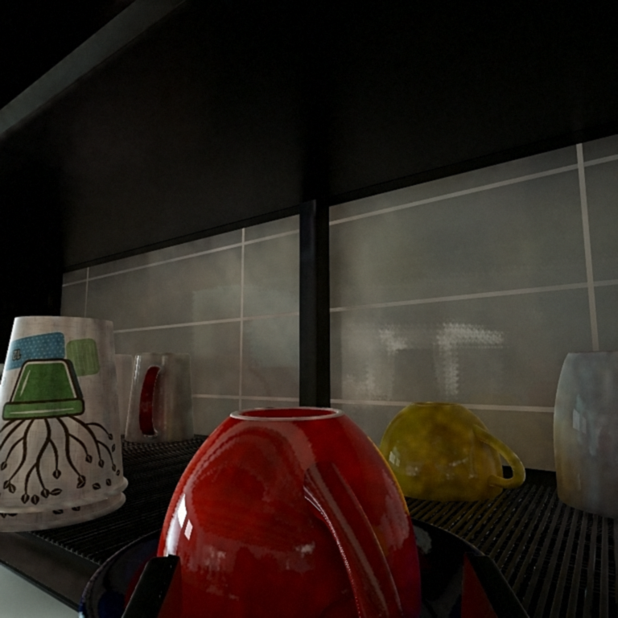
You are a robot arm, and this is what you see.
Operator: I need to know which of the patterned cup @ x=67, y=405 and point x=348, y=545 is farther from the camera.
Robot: patterned cup @ x=67, y=405
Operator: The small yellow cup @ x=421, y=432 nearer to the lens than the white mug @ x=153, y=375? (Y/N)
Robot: Y
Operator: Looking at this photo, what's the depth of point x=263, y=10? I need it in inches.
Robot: 9.9
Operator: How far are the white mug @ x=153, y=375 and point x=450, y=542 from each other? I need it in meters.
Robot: 0.454
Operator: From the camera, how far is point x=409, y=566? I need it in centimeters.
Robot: 14.4
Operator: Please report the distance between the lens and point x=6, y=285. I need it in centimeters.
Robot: 88.1
